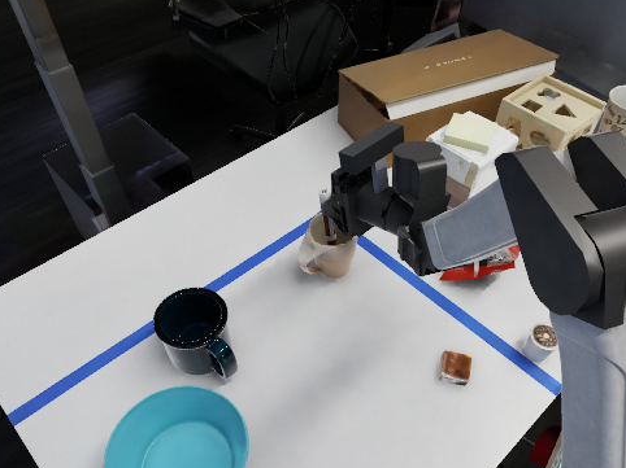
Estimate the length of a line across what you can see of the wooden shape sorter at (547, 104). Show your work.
Actual span ≈ 13.0 cm
Opposite edges: (524, 93), (584, 123)
Span in the image = √((584 − 524)² + (123 − 93)²) = 67 px
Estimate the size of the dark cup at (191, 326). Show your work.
Actual span ≈ 12.9 cm
Opposite edges: (185, 288), (200, 374)
Span in the image = √((200 − 185)² + (374 − 288)²) = 87 px
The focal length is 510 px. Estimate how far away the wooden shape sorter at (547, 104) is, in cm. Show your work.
Distance = focal length × actual span / span in the image = 510 × 13.0 / 67 = 99.0 cm
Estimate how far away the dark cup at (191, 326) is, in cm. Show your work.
Distance = focal length × actual span / span in the image = 510 × 12.9 / 87 = 75.6 cm
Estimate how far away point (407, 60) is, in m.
1.067
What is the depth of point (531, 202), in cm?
34.6
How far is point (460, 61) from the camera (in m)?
1.048
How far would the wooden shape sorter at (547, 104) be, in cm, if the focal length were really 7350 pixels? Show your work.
Distance = focal length × actual span / span in the image = 7350 × 13.0 / 67 = 1426.1 cm
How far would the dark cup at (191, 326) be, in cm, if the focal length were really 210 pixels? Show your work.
Distance = focal length × actual span / span in the image = 210 × 12.9 / 87 = 31.1 cm
